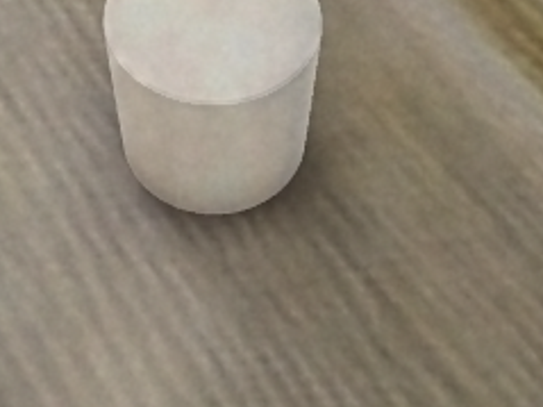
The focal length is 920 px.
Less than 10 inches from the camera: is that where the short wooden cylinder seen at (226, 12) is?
Yes.
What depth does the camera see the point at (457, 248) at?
Estimated at 5.6 inches.
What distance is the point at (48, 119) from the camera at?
It's 5.9 inches away.
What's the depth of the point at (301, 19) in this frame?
I'd say 4.8 inches.
